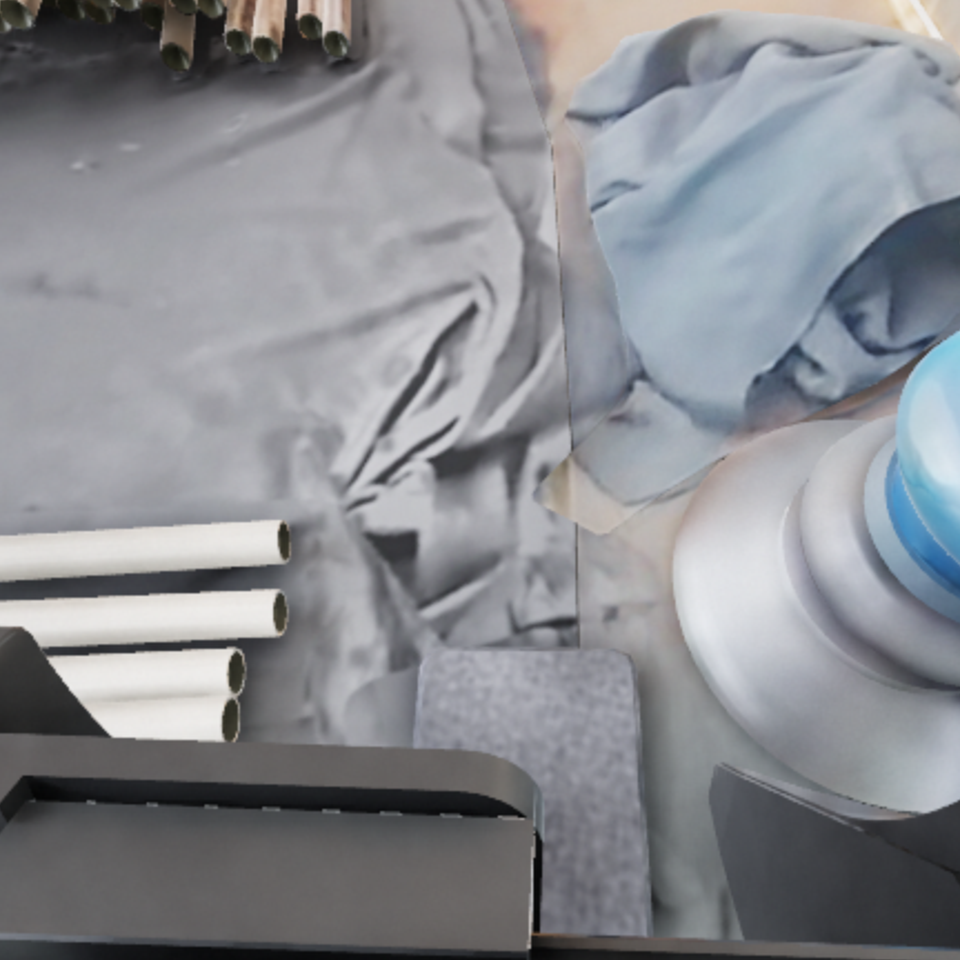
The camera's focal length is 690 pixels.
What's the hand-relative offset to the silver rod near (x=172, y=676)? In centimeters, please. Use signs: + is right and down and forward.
(-9.7, -0.6, +2.3)
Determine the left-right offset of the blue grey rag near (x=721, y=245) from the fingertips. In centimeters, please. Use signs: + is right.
+5.6
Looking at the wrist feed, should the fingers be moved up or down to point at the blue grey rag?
up
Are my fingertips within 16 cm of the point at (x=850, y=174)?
No.
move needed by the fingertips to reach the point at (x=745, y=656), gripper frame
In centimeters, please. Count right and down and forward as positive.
(+5.2, -0.3, +3.7)
